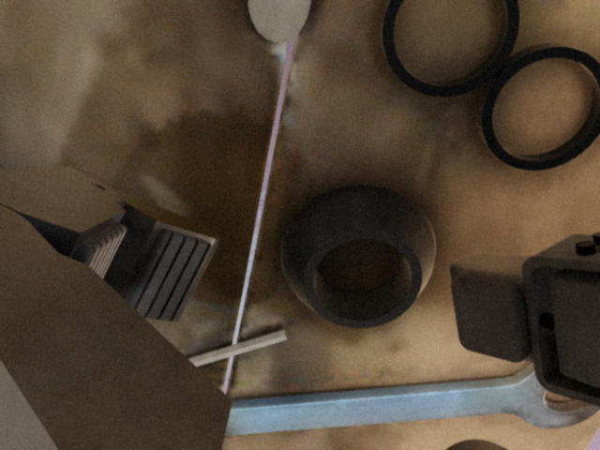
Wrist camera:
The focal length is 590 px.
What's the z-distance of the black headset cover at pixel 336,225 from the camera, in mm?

It's roughly 168 mm from the lens.

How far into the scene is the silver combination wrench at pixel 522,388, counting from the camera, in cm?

Around 21 cm.

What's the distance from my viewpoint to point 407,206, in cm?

Its depth is about 17 cm.

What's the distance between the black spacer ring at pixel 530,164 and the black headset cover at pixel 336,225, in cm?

Around 6 cm.

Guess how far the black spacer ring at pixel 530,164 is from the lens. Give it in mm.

The camera is 167 mm from the black spacer ring at pixel 530,164.

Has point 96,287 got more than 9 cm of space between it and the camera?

no

